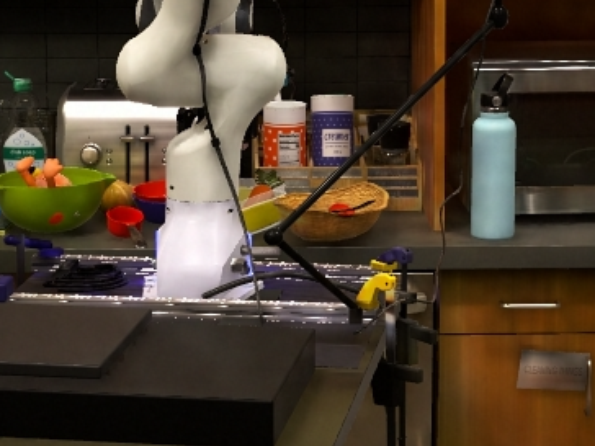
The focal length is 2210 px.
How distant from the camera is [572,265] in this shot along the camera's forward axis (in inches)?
144.93

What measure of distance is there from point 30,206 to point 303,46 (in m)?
0.739

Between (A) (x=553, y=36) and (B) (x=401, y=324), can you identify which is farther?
(A) (x=553, y=36)

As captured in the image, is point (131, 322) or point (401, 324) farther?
point (401, 324)

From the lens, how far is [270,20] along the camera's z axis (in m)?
4.193

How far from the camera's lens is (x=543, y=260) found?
3678 millimetres

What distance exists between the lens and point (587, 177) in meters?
3.821

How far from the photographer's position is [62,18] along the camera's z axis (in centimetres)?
418.1

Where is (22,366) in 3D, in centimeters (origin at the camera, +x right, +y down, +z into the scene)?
(-33.4, 17.4, 267.8)

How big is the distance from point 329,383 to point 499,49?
4.052ft

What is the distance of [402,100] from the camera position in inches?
166.60

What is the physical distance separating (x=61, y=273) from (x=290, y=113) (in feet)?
2.191

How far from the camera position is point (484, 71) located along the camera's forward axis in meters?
3.771

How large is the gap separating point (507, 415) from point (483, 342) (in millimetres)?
137

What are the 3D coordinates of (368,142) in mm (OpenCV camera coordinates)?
(99, -112, 3082)

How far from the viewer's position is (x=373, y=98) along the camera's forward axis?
4229 millimetres

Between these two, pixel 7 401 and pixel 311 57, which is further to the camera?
pixel 311 57
